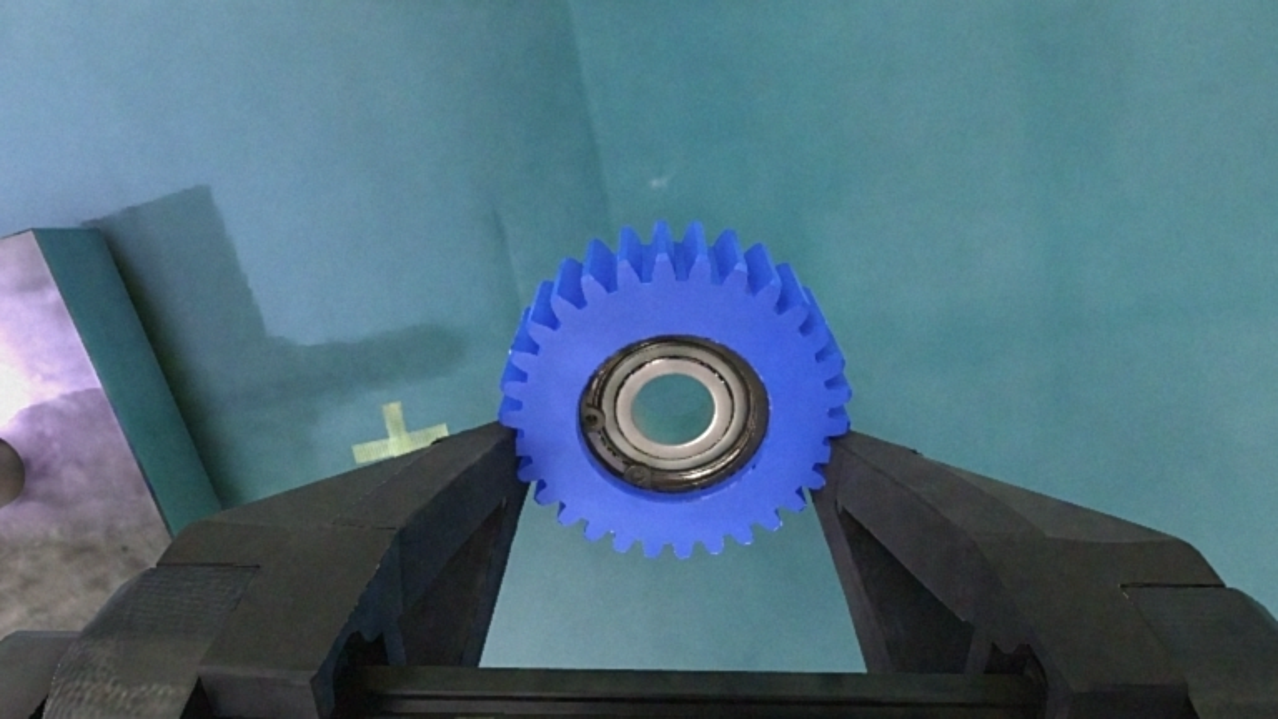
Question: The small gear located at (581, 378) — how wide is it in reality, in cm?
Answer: 6.0 cm

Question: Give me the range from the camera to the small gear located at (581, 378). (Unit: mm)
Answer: 140 mm

